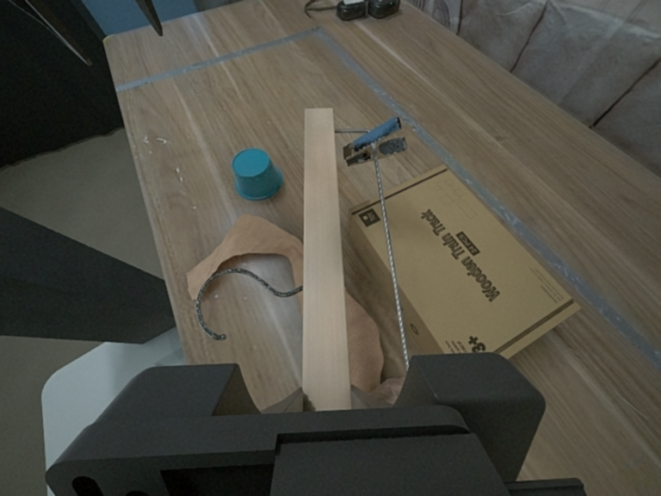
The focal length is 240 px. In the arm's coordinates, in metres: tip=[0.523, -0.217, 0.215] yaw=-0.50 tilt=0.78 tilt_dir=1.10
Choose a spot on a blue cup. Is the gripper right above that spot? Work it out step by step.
Blue cup: at (250, 172)
Going straight down, the gripper lands at: (329, 375)
Gap right in the picture ≈ -0.103 m
Gap up in the picture ≈ 0.263 m
Picture right, in the arm's axes = (cos(yaw), sin(yaw)) = (cos(-0.50), sin(-0.50)) = (0.878, -0.479)
Picture up, in the arm's axes = (-sin(yaw), cos(yaw)) = (0.479, 0.878)
Move = gap right × picture right + gap up × picture up = -0.103 × (0.878, -0.479) + 0.263 × (0.479, 0.878) = (0.036, 0.280) m
New position = tip + move = (0.523, -0.217) + (0.036, 0.280) = (0.559, 0.063) m
Length of the move = √(0.036² + 0.280²) = 0.282 m
Lined up (within 0.02 m)? 0.282 ≥ 0.02, so no
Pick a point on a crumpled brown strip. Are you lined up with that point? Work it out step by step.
Crumpled brown strip: at (261, 239)
Going straight down, the gripper lands at: (329, 375)
Gap right in the picture ≈ -0.087 m
Gap up in the picture ≈ 0.167 m
Picture right, in the arm's axes = (cos(yaw), sin(yaw)) = (cos(-0.50), sin(-0.50)) = (0.878, -0.479)
Picture up, in the arm's axes = (-sin(yaw), cos(yaw)) = (0.479, 0.878)
Move = gap right × picture right + gap up × picture up = -0.087 × (0.878, -0.479) + 0.167 × (0.479, 0.878) = (0.004, 0.188) m
New position = tip + move = (0.523, -0.217) + (0.004, 0.188) = (0.527, -0.029) m
Length of the move = √(0.004² + 0.188²) = 0.188 m
Lined up (within 0.02 m)? 0.188 ≥ 0.02, so no
